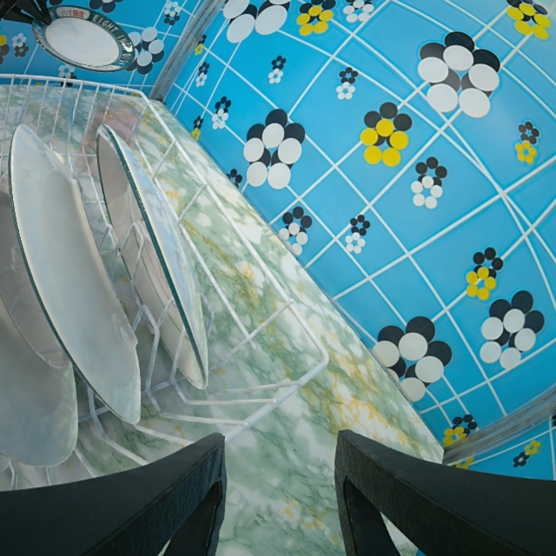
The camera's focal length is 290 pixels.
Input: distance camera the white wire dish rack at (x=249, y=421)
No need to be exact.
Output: 14 cm from the camera.
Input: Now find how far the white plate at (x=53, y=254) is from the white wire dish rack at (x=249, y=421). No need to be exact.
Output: Straight line: 12 cm.
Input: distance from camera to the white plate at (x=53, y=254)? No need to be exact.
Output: 8 cm from the camera.
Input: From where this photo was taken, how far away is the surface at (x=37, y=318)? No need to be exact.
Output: It's about 12 cm away.
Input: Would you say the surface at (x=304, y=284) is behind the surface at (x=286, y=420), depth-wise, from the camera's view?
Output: yes
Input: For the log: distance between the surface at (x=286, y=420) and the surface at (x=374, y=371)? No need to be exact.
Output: roughly 22 cm
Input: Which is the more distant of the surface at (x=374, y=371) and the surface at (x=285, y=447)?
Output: I'd go with the surface at (x=374, y=371).
